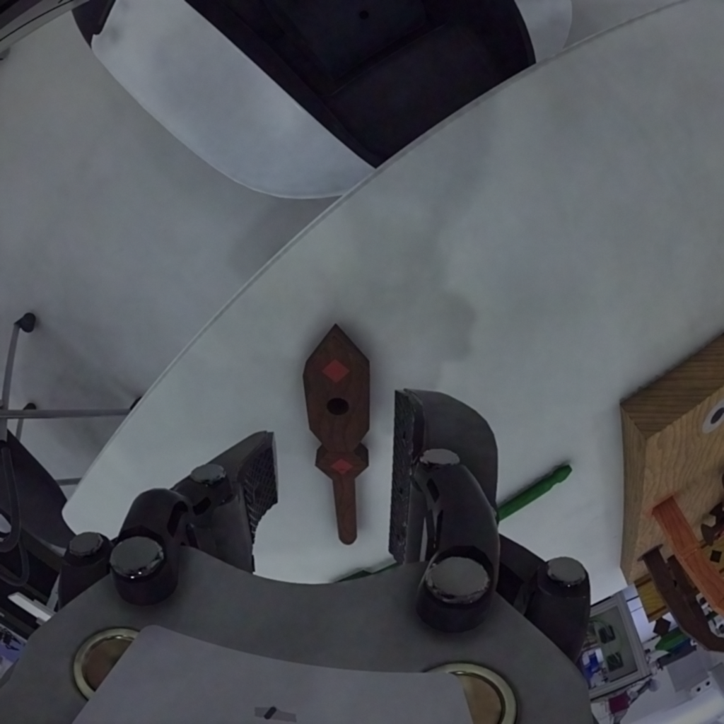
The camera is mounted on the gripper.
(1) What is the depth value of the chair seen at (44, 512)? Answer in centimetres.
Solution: 65.3 centimeters.
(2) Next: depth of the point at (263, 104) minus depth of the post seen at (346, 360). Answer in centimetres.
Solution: 19.6 centimeters.
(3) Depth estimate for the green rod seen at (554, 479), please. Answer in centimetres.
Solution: 16.9 centimeters.
